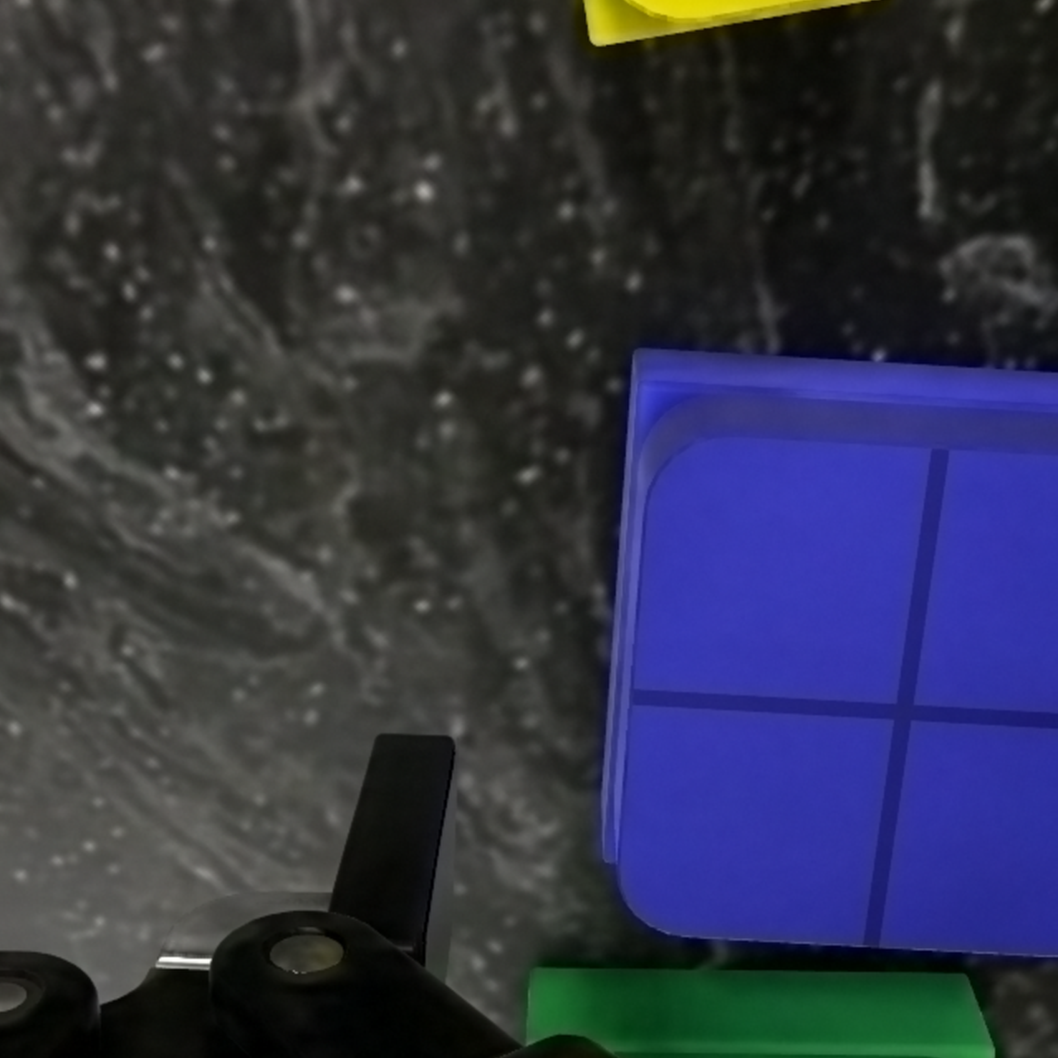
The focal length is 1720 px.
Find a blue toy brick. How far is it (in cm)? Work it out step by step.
Location: (959, 578)
Endpoints: (890, 948), (925, 364)
Size in pixels = sqrt((925 - 890)^2 + (948 - 364)^2) = 585 px
Actual size: about 6.9 cm
Depth = focal length * actual size / size in pixels = 1720 * 6.9 / 585 = 20.3 cm
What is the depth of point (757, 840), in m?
0.196
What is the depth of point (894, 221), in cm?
20.7
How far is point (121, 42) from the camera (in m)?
0.200
